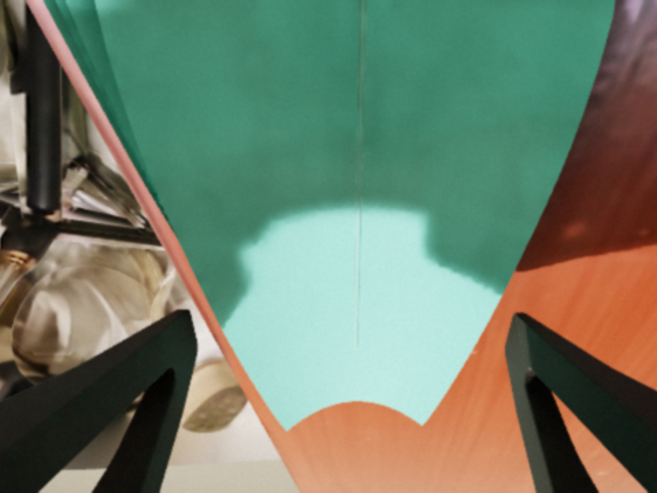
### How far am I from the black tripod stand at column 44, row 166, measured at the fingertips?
The gap is 0.44 m.

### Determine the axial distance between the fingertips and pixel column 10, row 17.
Roughly 0.31 m ahead of the tips.

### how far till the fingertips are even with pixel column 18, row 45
Around 0.31 m to go.

